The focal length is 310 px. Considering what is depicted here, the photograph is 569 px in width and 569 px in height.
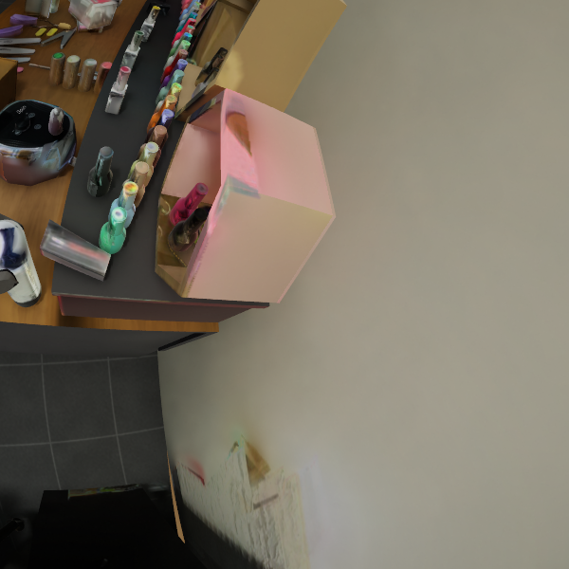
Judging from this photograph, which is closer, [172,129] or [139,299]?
[139,299]

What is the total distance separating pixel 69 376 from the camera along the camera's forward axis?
3.192ft

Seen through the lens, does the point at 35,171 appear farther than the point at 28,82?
No

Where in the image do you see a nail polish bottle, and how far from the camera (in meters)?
(102,183), 0.300 meters

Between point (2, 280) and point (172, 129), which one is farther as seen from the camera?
point (172, 129)

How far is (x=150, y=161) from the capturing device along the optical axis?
320 mm

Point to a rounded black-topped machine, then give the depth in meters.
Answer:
(8, 134), 0.307 meters

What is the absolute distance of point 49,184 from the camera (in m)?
0.423

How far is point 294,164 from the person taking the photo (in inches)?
10.11

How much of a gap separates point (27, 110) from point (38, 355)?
97.3 cm

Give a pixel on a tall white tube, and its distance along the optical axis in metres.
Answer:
(1, 248), 0.209 metres

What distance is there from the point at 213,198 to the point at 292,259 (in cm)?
18.9

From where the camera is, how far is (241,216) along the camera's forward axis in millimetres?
229

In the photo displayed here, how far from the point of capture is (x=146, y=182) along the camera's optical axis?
35.2cm

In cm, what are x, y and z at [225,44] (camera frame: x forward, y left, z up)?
(46.5, 11.6, 47.1)

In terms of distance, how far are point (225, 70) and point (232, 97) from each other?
9.2 centimetres

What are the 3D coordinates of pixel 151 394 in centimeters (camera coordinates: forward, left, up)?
(116.5, 56.4, -46.7)

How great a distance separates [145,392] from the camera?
1153 millimetres

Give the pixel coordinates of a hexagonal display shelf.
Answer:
(281,180)

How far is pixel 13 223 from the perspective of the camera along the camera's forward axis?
224mm

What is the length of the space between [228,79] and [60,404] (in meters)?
1.242
